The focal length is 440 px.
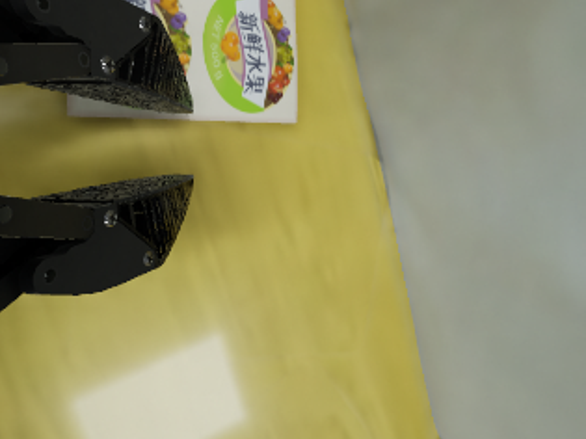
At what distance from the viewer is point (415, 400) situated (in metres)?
0.32

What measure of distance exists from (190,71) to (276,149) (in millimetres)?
61

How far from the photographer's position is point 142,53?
5.63 inches

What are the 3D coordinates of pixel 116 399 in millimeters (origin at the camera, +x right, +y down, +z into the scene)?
(-85, 87, 245)

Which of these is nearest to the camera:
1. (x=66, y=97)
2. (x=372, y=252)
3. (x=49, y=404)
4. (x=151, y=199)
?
(x=151, y=199)

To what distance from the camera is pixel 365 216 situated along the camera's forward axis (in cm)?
28.4

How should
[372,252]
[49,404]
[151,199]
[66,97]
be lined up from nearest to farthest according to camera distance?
[151,199]
[66,97]
[49,404]
[372,252]

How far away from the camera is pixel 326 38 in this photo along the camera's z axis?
255 millimetres

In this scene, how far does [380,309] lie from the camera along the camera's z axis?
11.78 inches

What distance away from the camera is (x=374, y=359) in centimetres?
30.3

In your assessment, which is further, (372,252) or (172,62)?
(372,252)

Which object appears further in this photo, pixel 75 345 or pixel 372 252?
pixel 372 252

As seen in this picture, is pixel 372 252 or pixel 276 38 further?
pixel 372 252

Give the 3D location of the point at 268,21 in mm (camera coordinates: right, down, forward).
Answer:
(-13, -110, 239)

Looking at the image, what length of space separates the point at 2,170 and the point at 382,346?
0.768 feet

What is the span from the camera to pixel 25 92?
0.684ft

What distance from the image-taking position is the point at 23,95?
209 mm

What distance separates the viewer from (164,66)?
155 millimetres

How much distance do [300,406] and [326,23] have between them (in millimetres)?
233

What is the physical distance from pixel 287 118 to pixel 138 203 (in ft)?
0.41

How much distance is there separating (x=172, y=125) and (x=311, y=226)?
9.7cm

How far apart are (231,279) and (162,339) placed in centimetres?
4.4

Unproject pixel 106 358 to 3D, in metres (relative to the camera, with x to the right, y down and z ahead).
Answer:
(-0.089, 0.066, 0.240)
